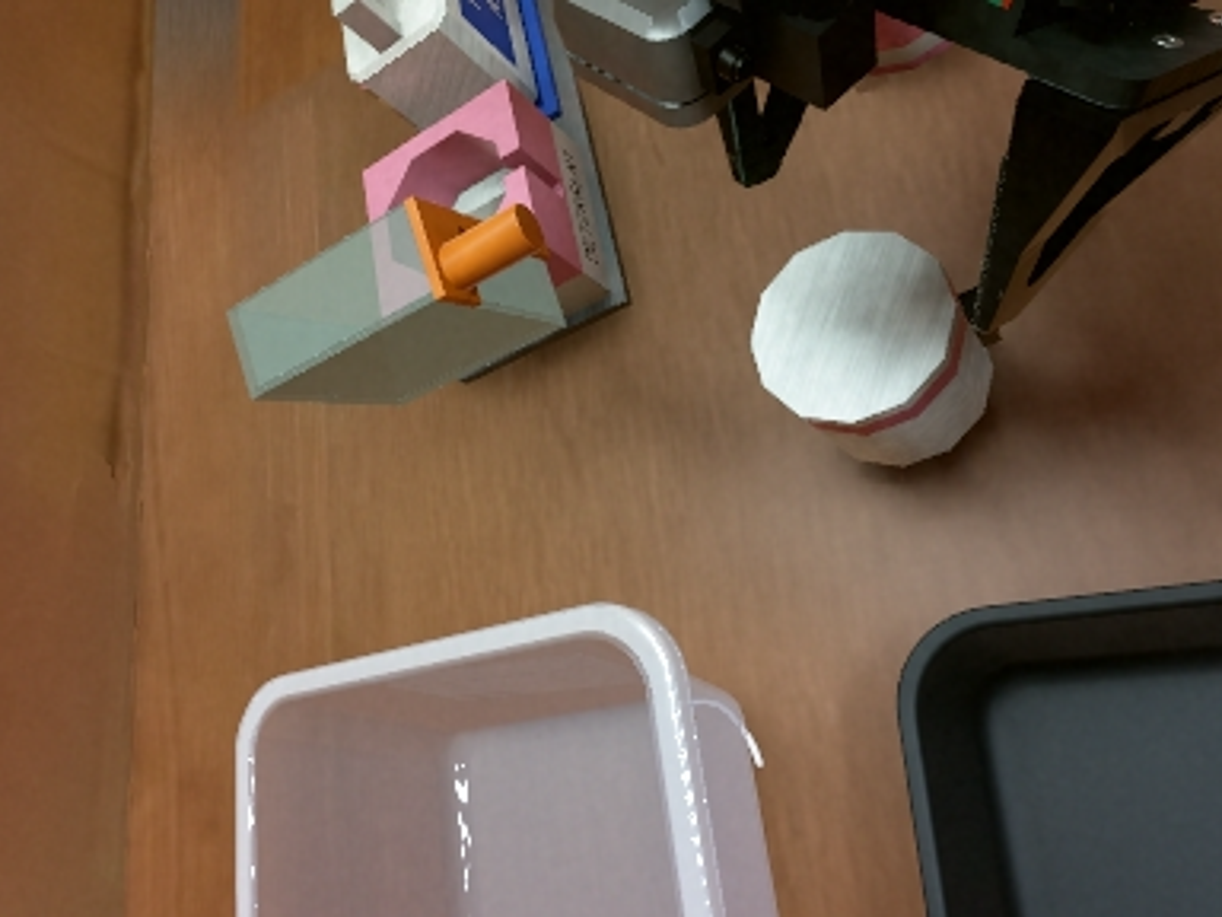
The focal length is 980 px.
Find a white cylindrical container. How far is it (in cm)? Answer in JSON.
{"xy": [867, 367], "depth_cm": 28.9}
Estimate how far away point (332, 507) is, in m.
0.52
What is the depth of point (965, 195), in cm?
36.5
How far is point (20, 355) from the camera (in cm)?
57.3
